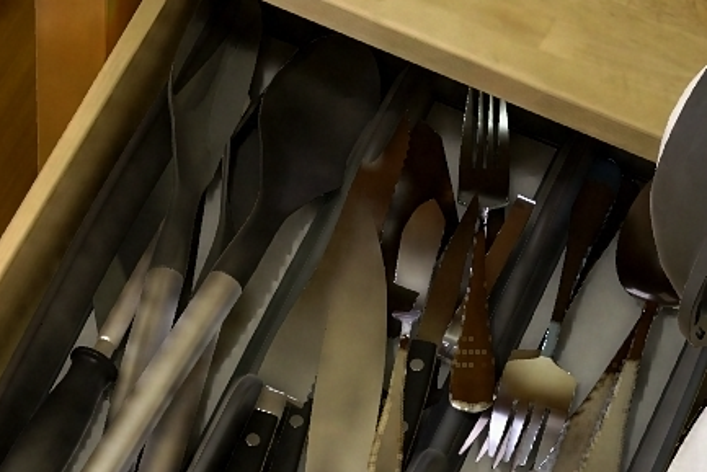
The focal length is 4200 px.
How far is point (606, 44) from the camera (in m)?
2.168
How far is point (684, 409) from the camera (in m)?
2.220
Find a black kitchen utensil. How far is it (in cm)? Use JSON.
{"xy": [198, 116], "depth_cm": 234.0}
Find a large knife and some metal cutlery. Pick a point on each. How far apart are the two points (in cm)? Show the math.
Large knife: pixel (346, 391), depth ≈ 225.2 cm
Metal cutlery: pixel (472, 389), depth ≈ 224.8 cm
Difference in the image plane ≈ 6.7 cm
Depth difference = 225.2 - 224.8 = 0.4 cm
Distance = sqrt(difference in the image plane^2 + depth difference^2) = sqrt(6.7^2 + 0.4^2) = 6.7 cm
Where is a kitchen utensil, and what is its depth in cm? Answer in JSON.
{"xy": [337, 95], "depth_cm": 236.4}
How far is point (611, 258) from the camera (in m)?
2.320
